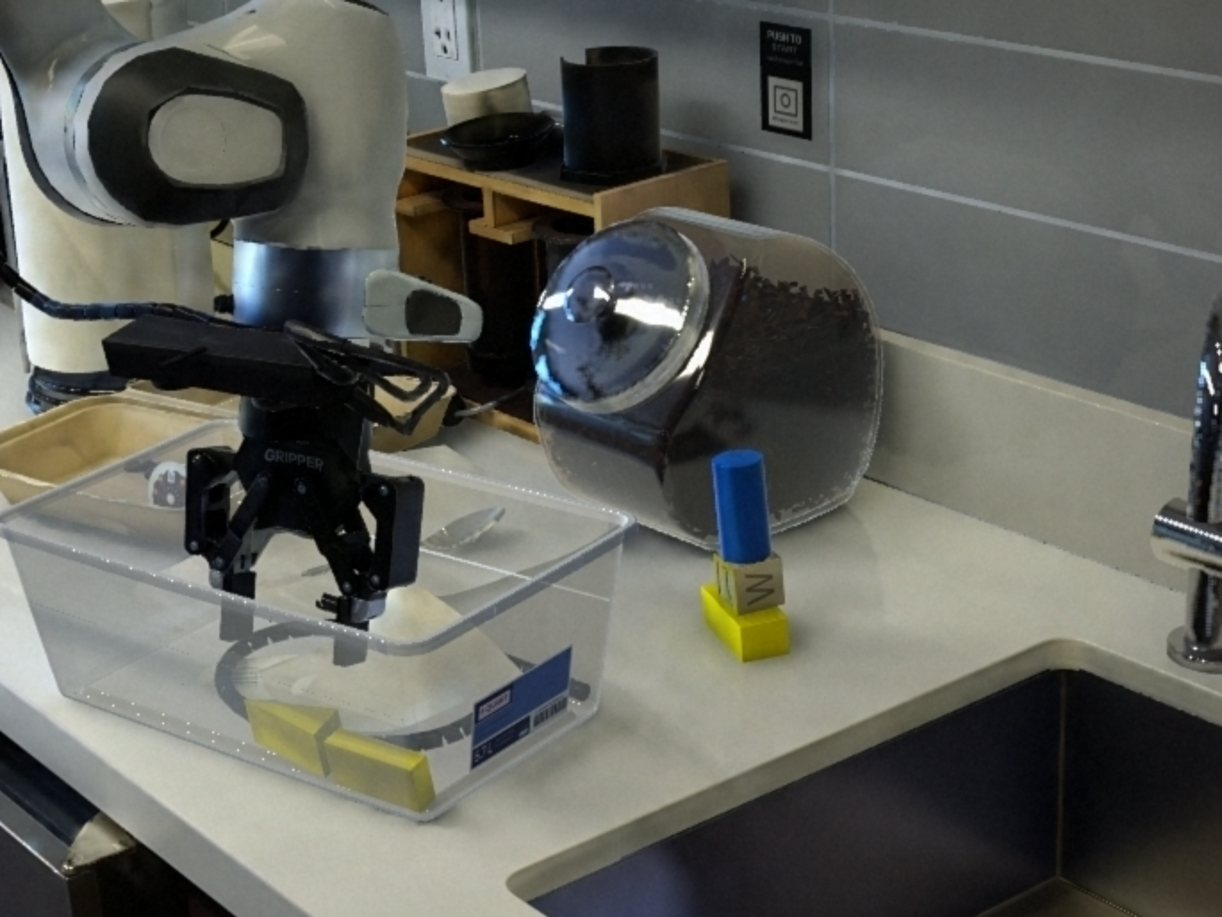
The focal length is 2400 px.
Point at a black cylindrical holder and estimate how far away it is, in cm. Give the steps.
Location: (605, 143)
Endpoints: (564, 116), (660, 116)
Size in the image = 660 - 564 = 96 px
Physical size ~ 6.6 cm
Depth = focal length * physical size / size in the image = 2400 * 6.6 / 96 = 165.0 cm
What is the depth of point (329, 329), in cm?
123.4
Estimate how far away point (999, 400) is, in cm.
151.4
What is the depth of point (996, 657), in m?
1.370
